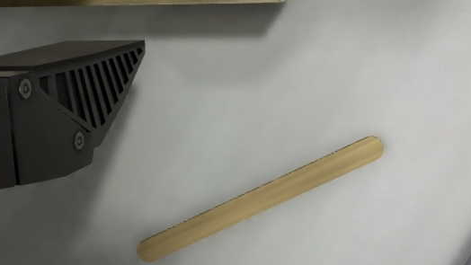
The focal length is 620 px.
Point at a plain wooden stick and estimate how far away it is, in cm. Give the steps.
Pixel: (235, 213)
Opposite edges: (138, 255), (381, 143)
Apparent span = √((381 - 138)² + (255 - 143)²) = 268 px
Real span ≈ 11.0 cm
Distance = focal length × real span / apparent span = 620 × 11.0 / 268 = 25.4 cm
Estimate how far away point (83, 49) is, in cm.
17.7
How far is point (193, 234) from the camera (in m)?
0.250
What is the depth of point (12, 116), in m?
0.131
